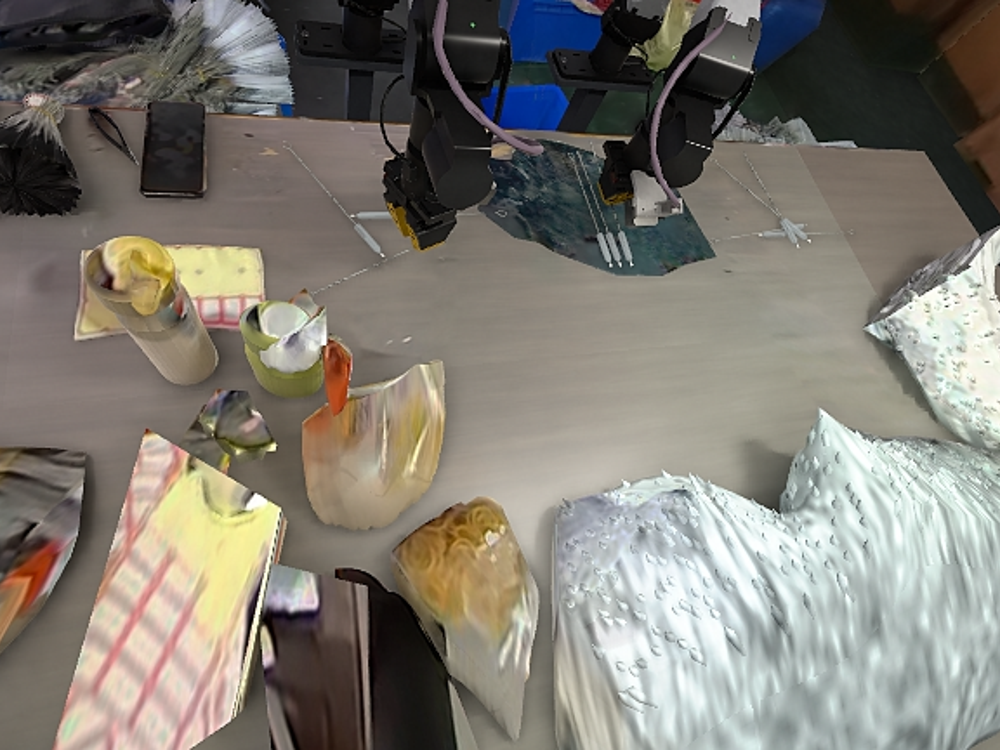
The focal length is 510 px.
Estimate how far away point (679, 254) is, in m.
0.855
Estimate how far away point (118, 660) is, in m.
0.408
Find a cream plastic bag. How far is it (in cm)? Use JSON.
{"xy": [400, 457], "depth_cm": 55.7}
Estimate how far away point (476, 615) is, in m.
0.527
